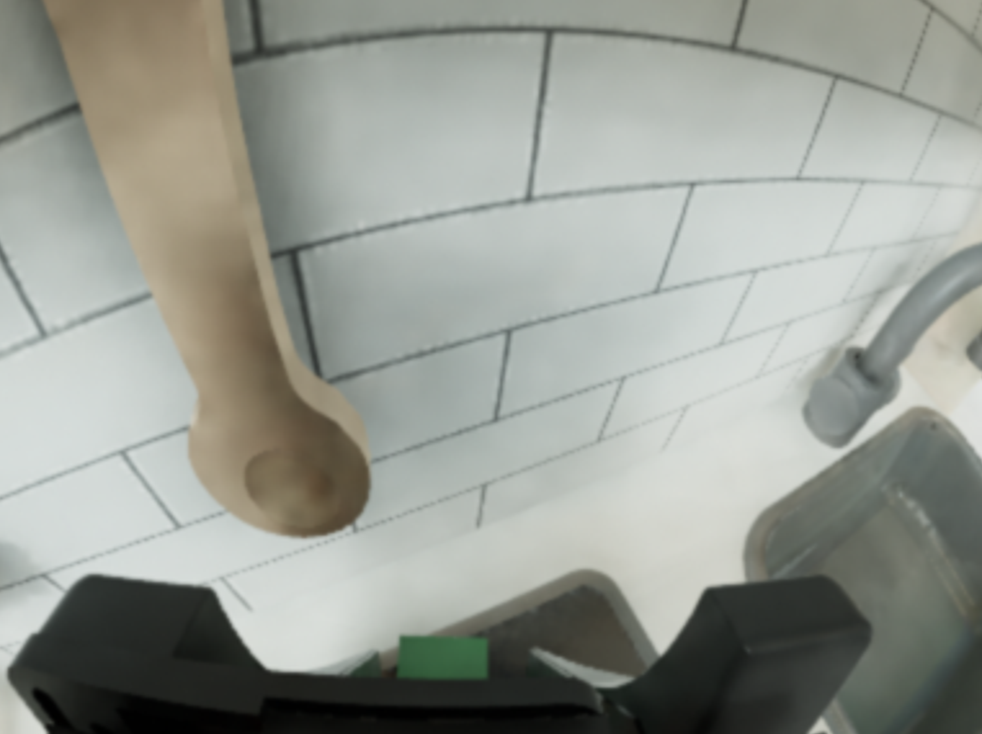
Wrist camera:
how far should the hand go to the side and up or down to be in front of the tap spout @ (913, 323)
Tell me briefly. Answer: Slide 216mm to the right and 95mm up.
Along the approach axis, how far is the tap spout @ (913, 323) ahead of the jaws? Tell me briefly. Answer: Approximately 82mm.
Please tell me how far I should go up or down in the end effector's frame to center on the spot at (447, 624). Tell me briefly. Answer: It's 23mm down in the gripper's frame.
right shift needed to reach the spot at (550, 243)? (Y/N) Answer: Y.
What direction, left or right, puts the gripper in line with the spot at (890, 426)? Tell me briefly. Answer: I'm going with right.
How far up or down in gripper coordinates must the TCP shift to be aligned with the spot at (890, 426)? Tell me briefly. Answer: The gripper should go 20mm up.
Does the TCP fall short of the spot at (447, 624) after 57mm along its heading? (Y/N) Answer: N.
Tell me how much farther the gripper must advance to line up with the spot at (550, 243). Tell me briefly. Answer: Roughly 16mm.
